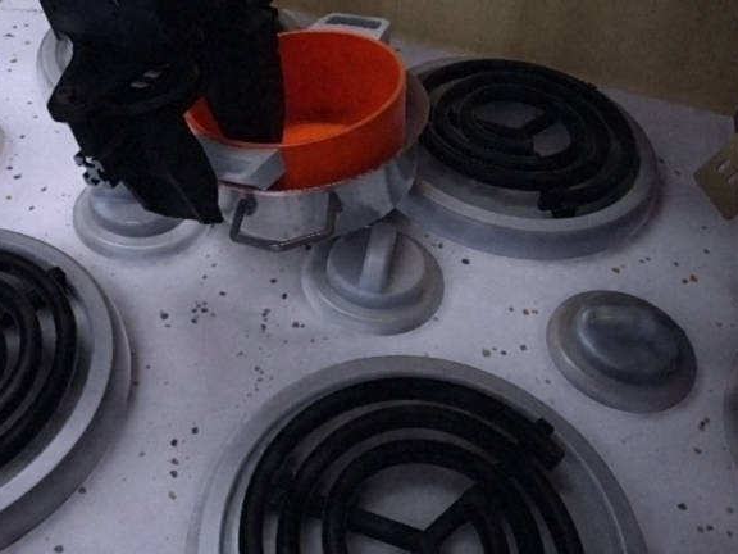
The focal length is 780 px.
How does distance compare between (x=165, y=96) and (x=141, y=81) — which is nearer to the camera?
(x=165, y=96)

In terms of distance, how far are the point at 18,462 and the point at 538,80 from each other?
0.281 meters

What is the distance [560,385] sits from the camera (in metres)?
0.279

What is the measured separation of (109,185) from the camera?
0.222m

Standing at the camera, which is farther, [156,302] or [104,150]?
[156,302]

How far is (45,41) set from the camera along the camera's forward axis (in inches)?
14.41

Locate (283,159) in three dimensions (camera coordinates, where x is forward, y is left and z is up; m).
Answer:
(0.269, 0.029, 0.040)

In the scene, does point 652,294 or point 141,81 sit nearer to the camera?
point 652,294

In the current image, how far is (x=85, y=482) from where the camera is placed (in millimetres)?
233

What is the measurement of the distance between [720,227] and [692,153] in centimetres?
5.2

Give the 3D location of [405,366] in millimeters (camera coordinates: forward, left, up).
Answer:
(262, -12, -30)

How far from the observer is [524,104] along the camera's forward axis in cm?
38.4

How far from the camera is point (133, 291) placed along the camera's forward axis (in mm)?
285

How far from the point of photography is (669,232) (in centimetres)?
34.2

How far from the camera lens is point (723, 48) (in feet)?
1.270

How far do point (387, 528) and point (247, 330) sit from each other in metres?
0.091

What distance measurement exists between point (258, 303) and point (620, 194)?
0.547ft
